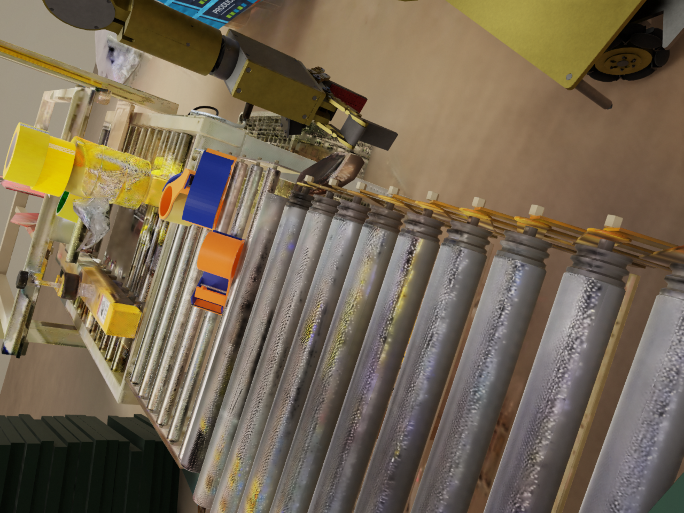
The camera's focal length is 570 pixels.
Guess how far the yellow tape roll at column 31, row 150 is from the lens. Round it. 114 centimetres.
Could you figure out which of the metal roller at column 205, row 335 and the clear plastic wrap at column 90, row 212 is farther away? The clear plastic wrap.
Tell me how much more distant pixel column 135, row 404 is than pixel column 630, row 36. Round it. 30 centimetres.
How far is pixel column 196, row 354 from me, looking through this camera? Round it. 109 centimetres.
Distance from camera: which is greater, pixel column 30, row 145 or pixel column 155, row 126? Pixel column 155, row 126.
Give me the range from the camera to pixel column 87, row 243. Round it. 126 centimetres.
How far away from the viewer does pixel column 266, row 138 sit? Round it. 195 centimetres.
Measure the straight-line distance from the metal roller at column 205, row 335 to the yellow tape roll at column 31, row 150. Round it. 51 centimetres.
